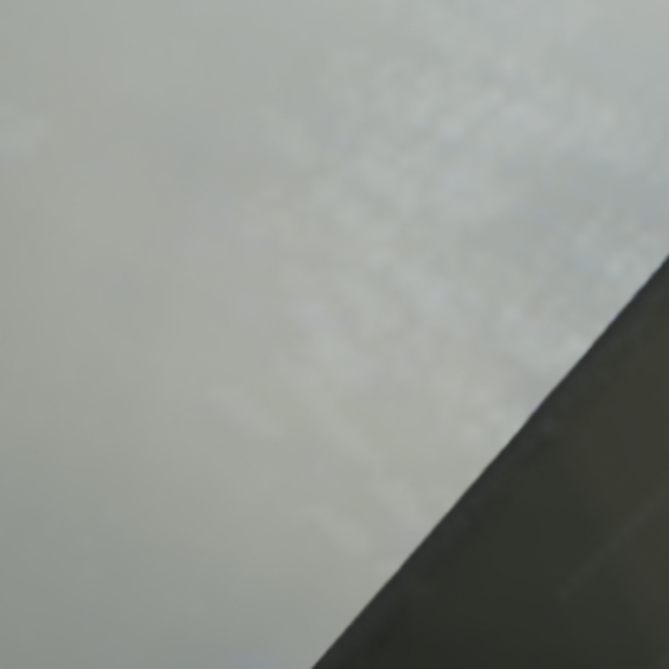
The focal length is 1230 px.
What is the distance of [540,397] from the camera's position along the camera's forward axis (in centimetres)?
64.3

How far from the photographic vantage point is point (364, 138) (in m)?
0.525

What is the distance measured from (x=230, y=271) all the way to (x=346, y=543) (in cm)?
20.4

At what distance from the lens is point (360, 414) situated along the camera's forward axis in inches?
24.85

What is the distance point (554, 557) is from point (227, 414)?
7.87 inches

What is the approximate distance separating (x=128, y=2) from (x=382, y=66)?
10.8cm

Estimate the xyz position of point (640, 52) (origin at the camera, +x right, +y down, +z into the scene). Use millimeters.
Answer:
(128, -119, 519)

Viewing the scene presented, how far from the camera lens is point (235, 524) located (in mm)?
670

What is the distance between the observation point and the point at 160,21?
0.475m

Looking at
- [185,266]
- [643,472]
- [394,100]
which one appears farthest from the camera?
[643,472]

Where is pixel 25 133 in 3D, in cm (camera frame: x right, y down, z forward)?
(-12.8, -8.3, 49.7)

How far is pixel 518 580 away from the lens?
0.697 meters

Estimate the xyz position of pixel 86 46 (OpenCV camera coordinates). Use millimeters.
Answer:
(-98, -114, 477)

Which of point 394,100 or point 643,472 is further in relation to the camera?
point 643,472

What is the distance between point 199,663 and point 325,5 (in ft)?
1.397

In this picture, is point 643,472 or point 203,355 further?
point 643,472

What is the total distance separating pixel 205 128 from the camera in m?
0.510

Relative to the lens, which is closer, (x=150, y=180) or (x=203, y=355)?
(x=150, y=180)

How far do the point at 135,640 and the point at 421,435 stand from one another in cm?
21.6

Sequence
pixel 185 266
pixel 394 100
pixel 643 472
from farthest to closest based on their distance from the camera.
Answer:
pixel 643 472
pixel 185 266
pixel 394 100

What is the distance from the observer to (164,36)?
0.479 m

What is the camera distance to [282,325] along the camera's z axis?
1.921 ft

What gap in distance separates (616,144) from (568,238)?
0.052 m
